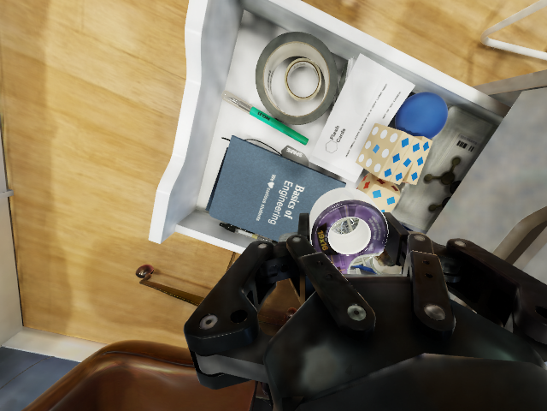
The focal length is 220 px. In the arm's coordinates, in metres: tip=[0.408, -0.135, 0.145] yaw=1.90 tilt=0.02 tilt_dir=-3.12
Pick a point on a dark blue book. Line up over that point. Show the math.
Dark blue book: at (286, 186)
Going straight down, the gripper lands at: (325, 176)
Offset right in the picture ≈ -0.056 m
Offset up in the picture ≈ -0.013 m
Picture right, in the arm's axes = (cos(yaw), sin(yaw)) = (cos(1.90), sin(1.90)) = (-0.323, 0.946)
Picture up, in the arm's axes = (-sin(yaw), cos(yaw)) = (-0.946, -0.323)
Move = offset right × picture right + offset up × picture up = -0.056 × (-0.323, 0.946) + (-0.013) × (-0.946, -0.323) = (0.030, -0.049) m
Target = tip + move = (0.408, -0.135) + (0.030, -0.049) = (0.438, -0.184) m
Distance to move = √(0.030² + (-0.049)²) = 0.057 m
Lined up already (within 0.02 m)? 0.057 ≥ 0.02, so no
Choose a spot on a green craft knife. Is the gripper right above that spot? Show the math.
Green craft knife: at (263, 116)
Going straight down, the gripper lands at: (325, 176)
Offset right in the picture ≈ -0.087 m
Offset up in the picture ≈ 0.083 m
Picture right, in the arm's axes = (cos(yaw), sin(yaw)) = (cos(1.90), sin(1.90)) = (-0.323, 0.946)
Picture up, in the arm's axes = (-sin(yaw), cos(yaw)) = (-0.946, -0.323)
Move = offset right × picture right + offset up × picture up = -0.087 × (-0.323, 0.946) + 0.083 × (-0.946, -0.323) = (-0.050, -0.109) m
Target = tip + move = (0.408, -0.135) + (-0.050, -0.109) = (0.358, -0.244) m
Distance to move = √((-0.050)² + (-0.109)²) = 0.120 m
Lined up (within 0.02 m)? 0.120 ≥ 0.02, so no
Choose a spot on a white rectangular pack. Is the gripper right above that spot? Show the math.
White rectangular pack: at (342, 134)
Going straight down, the gripper lands at: (325, 176)
Offset right in the picture ≈ 0.022 m
Offset up in the picture ≈ 0.058 m
Picture right, in the arm's axes = (cos(yaw), sin(yaw)) = (cos(1.90), sin(1.90)) = (-0.323, 0.946)
Picture up, in the arm's axes = (-sin(yaw), cos(yaw)) = (-0.946, -0.323)
Move = offset right × picture right + offset up × picture up = 0.022 × (-0.323, 0.946) + 0.058 × (-0.946, -0.323) = (-0.062, 0.002) m
Target = tip + move = (0.408, -0.135) + (-0.062, 0.002) = (0.346, -0.133) m
Distance to move = √((-0.062)² + 0.002²) = 0.062 m
Lined up (within 0.02 m)? 0.062 ≥ 0.02, so no
